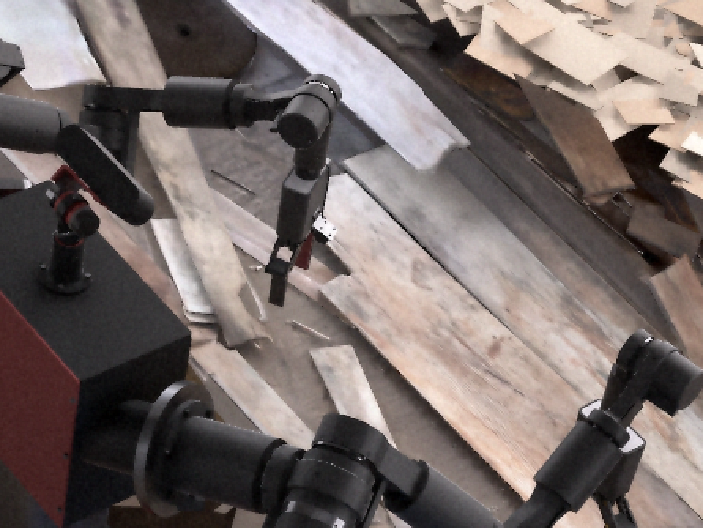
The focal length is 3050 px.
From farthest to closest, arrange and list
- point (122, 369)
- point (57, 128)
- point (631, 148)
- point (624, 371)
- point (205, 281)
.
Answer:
point (631, 148) > point (205, 281) > point (57, 128) > point (624, 371) > point (122, 369)

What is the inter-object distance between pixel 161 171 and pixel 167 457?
1.08 metres

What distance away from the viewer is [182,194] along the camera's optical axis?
15.057 feet

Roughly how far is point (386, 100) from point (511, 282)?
1.294 ft

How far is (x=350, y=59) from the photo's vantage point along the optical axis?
483.0 cm

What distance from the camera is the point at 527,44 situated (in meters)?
4.88

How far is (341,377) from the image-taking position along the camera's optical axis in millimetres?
4380

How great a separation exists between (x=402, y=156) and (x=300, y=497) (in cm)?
122.8

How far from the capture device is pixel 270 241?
4.57m

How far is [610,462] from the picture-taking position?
384.2 cm

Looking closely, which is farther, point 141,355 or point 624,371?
point 624,371

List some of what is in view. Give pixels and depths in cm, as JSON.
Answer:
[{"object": "long brown wood scrap", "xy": [673, 289], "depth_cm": 455.0}, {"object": "large brown scrap", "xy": [604, 172], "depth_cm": 467.4}, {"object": "long whitish wood plank", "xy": [301, 21], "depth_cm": 488.1}]

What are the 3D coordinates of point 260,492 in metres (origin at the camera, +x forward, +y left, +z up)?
(3.592, 0.107, -0.270)

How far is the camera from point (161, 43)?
482.6 centimetres

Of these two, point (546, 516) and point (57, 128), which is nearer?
point (546, 516)

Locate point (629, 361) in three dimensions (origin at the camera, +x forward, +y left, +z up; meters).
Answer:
(3.876, -0.354, -0.124)

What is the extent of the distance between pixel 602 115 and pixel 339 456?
139.5 cm

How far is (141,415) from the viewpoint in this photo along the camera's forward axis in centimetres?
366.2
